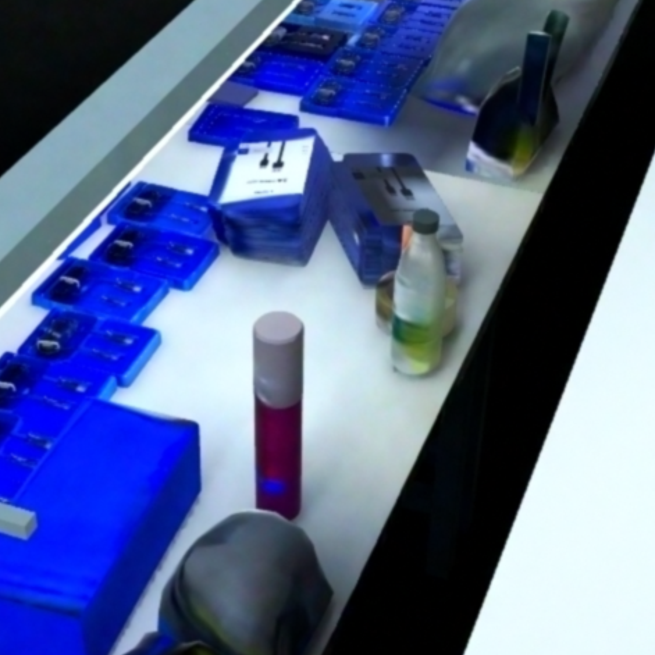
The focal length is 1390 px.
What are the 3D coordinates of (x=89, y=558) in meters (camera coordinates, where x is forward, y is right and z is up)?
(1.253, -0.216, -0.209)

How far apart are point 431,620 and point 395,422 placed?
83.4 centimetres

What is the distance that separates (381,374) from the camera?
164.7 cm

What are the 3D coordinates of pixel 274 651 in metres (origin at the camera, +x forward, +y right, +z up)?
(1.231, -0.047, -0.288)

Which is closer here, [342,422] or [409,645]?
[342,422]

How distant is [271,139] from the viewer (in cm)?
191.8

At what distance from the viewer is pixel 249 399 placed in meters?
1.60

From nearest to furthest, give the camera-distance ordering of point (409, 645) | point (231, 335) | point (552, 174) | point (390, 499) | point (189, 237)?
point (390, 499), point (231, 335), point (189, 237), point (552, 174), point (409, 645)

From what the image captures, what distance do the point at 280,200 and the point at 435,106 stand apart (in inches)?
20.46

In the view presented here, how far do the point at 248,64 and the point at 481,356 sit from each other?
604 mm

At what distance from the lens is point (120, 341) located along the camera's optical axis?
5.454 feet

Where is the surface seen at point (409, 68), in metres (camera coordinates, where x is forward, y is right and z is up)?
(2.264, 0.131, 0.415)

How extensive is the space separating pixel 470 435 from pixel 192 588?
3.903 ft

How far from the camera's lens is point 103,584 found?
4.053 ft

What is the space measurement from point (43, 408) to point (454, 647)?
0.98 meters

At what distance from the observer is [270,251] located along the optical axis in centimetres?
181.4

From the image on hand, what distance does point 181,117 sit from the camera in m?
1.03

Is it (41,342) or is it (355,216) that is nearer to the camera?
(41,342)

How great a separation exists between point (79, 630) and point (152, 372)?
48.5cm

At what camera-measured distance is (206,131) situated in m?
2.11

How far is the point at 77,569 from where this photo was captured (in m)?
1.24

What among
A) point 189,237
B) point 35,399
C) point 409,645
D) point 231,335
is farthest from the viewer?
point 409,645

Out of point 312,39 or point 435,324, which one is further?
point 312,39
